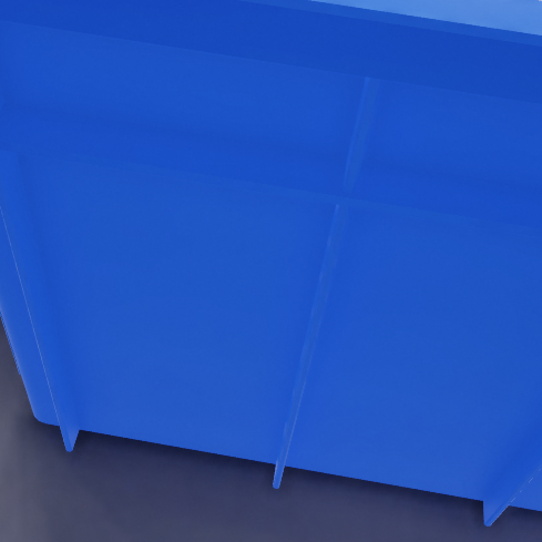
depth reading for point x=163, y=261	32.4 centimetres
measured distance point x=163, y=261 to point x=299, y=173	9.1 centimetres
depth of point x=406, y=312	32.9 centimetres
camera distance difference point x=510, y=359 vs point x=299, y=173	8.5 centimetres
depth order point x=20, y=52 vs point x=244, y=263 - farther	point x=244, y=263
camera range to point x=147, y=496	45.7 centimetres
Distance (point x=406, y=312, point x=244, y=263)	7.4 centimetres
